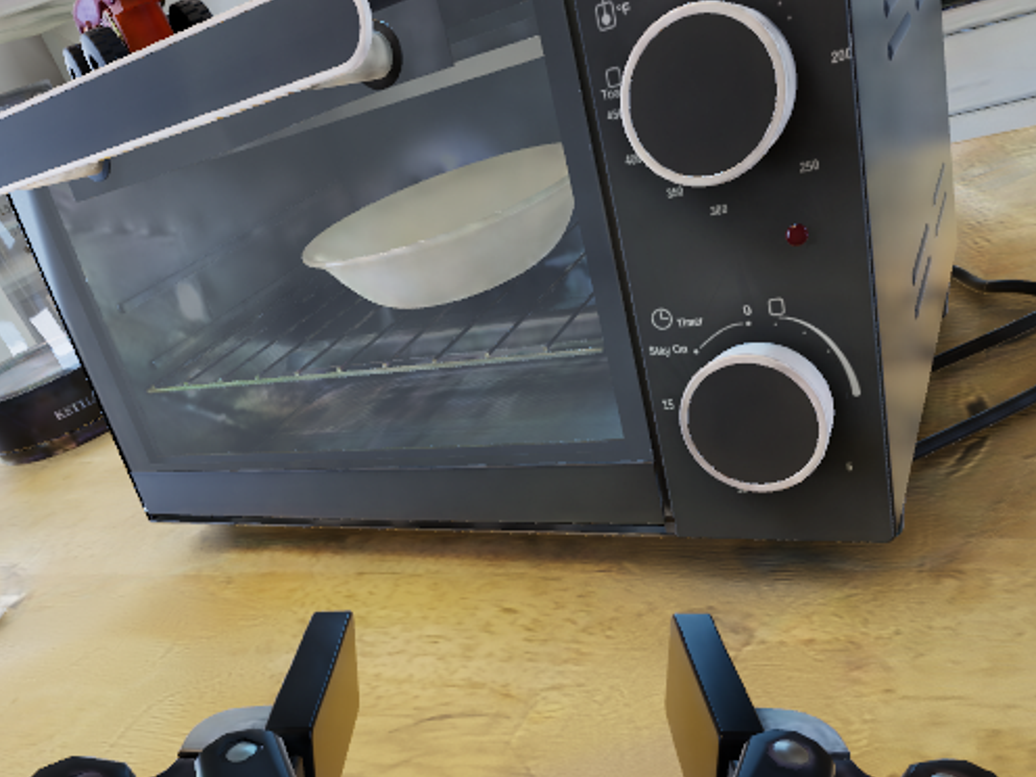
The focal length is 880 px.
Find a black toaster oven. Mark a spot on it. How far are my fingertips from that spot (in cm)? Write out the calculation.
Where the fingertips would meet: at (510, 645), depth ≈ 16.6 cm
Black toaster oven: at (681, 136), depth ≈ 22.2 cm
Forward = object depth − fingertip depth = 22.2 − 16.6 = 5.6 cm
Right of the fingertips ≈ 4.4 cm
Down from the fingertips ≈ -11.8 cm
Straight-line distance = √(forward² + right² + down²) = √(5.6² + 4.4² + (-11.8)²) = 13.8 cm
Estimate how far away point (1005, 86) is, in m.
1.308
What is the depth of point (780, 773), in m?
0.112
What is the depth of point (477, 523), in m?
0.346
